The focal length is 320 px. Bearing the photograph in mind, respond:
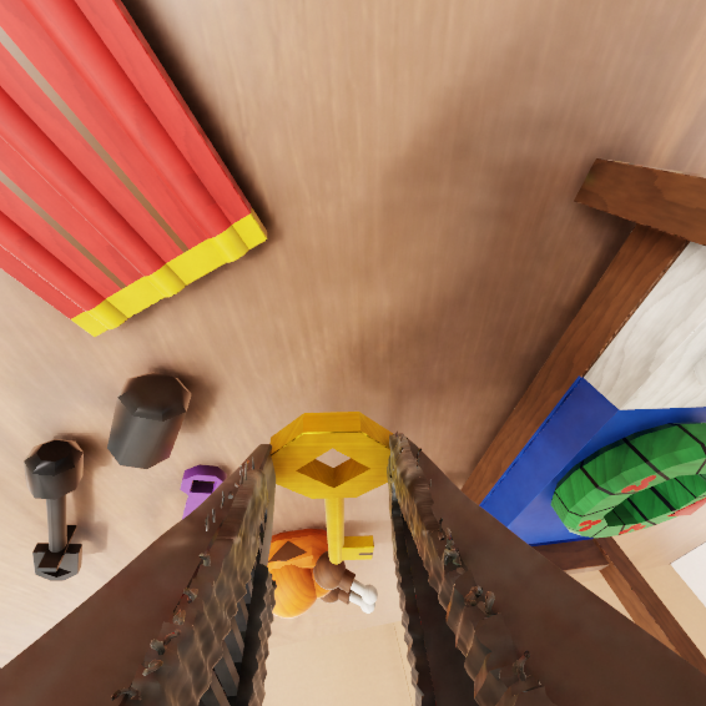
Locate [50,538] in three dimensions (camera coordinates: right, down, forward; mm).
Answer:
(-150, 91, 148)

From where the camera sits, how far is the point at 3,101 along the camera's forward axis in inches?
2.36

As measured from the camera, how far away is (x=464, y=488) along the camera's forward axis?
0.192 m

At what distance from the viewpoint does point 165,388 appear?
0.110 metres

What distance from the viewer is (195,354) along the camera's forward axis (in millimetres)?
117

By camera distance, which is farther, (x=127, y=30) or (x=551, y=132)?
(x=551, y=132)

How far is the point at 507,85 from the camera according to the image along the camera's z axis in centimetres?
8.7

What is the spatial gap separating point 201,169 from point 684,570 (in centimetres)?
71.3

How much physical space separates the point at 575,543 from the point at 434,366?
14.2 cm

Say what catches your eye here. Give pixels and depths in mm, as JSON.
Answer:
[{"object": "dark grey rod", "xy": [60, 458], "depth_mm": 120}, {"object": "black cylinder", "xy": [145, 415], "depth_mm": 102}, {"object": "key", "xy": [366, 444], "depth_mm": 86}, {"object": "wreath", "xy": [600, 500], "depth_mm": 120}]

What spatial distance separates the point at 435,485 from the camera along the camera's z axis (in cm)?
6.5

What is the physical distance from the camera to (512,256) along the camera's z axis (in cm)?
11.9

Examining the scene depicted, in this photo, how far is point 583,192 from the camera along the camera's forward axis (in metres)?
0.106

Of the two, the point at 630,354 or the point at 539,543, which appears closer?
the point at 630,354

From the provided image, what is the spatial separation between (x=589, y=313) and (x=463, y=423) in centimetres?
8.1

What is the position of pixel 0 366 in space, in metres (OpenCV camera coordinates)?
(-0.123, 0.005, 0.105)

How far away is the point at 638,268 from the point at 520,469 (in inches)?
3.65
